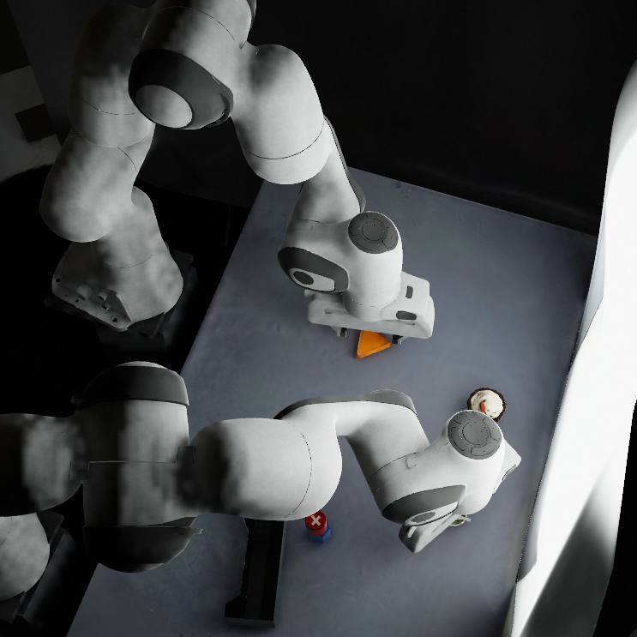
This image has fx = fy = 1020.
1. Estimate the real-world distance between point (362, 350) and point (320, 203). Answer in a sentence.
In the real scene, point (362, 350) and point (320, 203) are separated by 0.30 metres, point to point.
2. I want to know how far point (237, 511) is from the camera. Answer in a sentence.
The estimated depth of point (237, 511) from the camera is 1.05 metres.
3. If I'm looking through this camera, how far away is point (362, 350)? Answer in a sentence.
In this image, the depth of point (362, 350) is roughly 1.67 metres.
